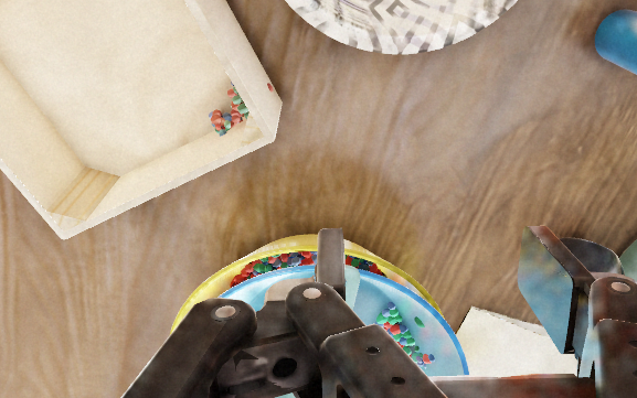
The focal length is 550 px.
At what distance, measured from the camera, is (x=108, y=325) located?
41.1 centimetres

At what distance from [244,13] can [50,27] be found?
0.343ft

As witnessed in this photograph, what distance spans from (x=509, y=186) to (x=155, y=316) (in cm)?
26.8

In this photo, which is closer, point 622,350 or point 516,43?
point 622,350

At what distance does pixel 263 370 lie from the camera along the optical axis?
11.8cm

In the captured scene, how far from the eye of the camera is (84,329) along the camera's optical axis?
0.413 metres

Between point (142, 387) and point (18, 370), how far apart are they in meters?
0.402

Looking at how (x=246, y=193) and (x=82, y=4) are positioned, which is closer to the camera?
(x=82, y=4)

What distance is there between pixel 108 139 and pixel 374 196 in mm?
168

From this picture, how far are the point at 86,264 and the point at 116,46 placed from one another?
154 mm

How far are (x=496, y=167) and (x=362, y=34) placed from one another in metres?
0.136

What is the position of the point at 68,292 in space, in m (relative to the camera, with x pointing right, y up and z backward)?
(-0.174, -0.067, -0.398)

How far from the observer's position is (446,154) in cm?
35.1

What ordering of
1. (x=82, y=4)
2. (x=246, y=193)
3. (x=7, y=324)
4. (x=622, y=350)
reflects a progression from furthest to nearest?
(x=7, y=324), (x=246, y=193), (x=82, y=4), (x=622, y=350)

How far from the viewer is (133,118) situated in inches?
13.22

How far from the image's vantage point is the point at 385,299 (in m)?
0.363

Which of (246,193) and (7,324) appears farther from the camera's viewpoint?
(7,324)

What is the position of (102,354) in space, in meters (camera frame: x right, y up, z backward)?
(-0.162, -0.118, -0.424)

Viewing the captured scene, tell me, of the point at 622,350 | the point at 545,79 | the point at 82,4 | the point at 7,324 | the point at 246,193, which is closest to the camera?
the point at 622,350

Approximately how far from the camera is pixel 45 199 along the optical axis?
11.91 inches

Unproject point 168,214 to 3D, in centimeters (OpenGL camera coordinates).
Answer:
(-9.8, -1.1, -37.0)

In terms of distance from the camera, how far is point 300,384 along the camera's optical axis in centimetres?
12.3

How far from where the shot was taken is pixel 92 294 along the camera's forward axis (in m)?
0.399
